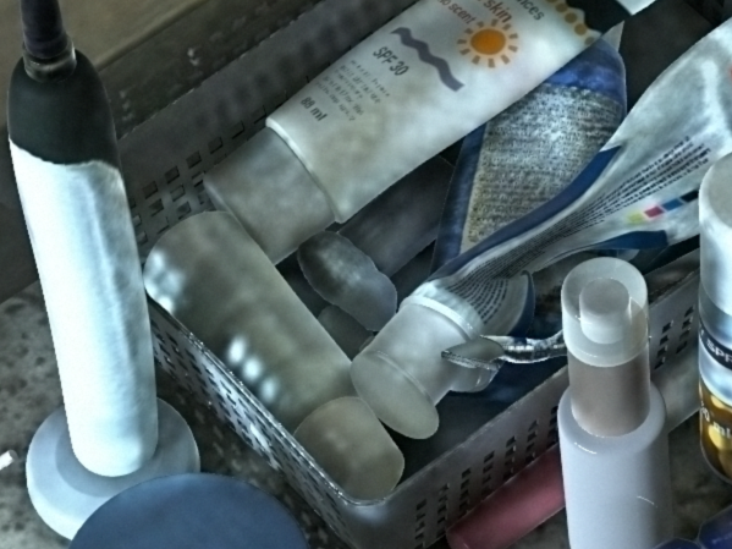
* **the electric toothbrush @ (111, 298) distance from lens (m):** 1.28
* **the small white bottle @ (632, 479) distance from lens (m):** 1.29
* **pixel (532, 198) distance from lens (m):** 1.39
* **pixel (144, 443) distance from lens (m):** 1.34
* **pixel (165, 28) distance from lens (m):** 1.36
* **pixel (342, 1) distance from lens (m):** 1.39
